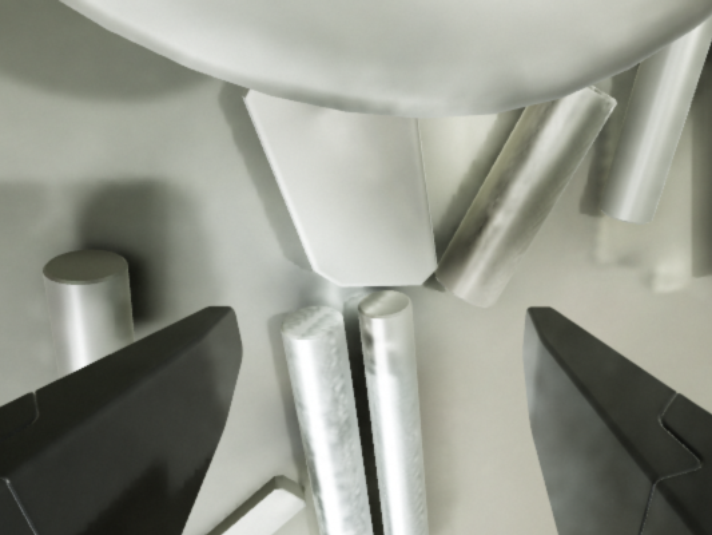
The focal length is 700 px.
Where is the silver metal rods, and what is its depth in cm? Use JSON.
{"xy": [330, 459], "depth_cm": 36.0}
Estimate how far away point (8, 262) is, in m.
0.31
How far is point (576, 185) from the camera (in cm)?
34.6
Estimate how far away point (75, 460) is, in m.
0.07
